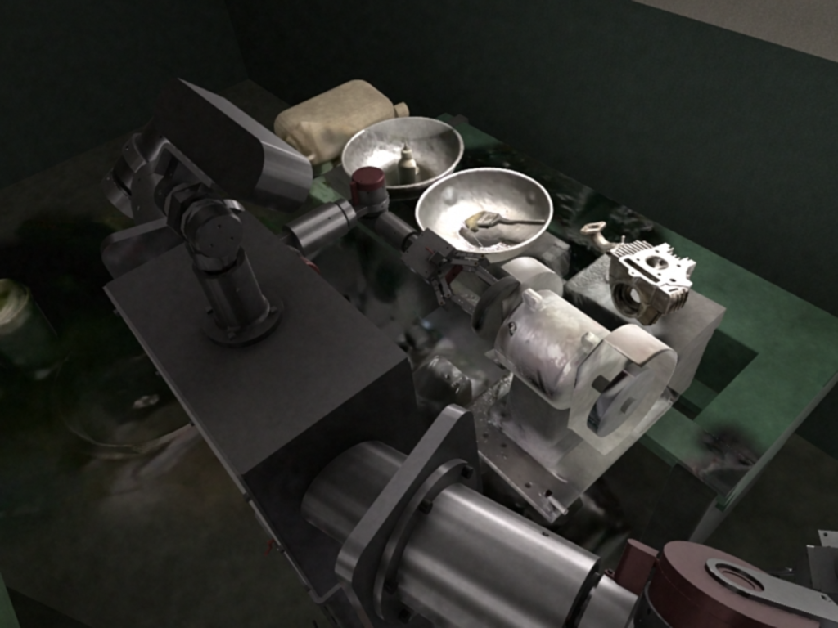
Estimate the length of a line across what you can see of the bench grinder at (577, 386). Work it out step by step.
Real size ~ 27.6 cm
Edge pixels: (497, 335), (636, 425)
Apparent size = sqrt((636 - 497)**2 + (425 - 335)**2) = 166 px
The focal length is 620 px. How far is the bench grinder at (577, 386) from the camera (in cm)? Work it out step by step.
Distance = focal length * real size / apparent size = 620 * 27.6 / 166 = 103.1 cm
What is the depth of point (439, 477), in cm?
47.2
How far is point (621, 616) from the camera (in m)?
0.403
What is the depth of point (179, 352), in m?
0.530
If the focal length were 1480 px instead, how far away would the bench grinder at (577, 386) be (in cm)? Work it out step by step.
Distance = focal length * real size / apparent size = 1480 * 27.6 / 166 = 246.1 cm
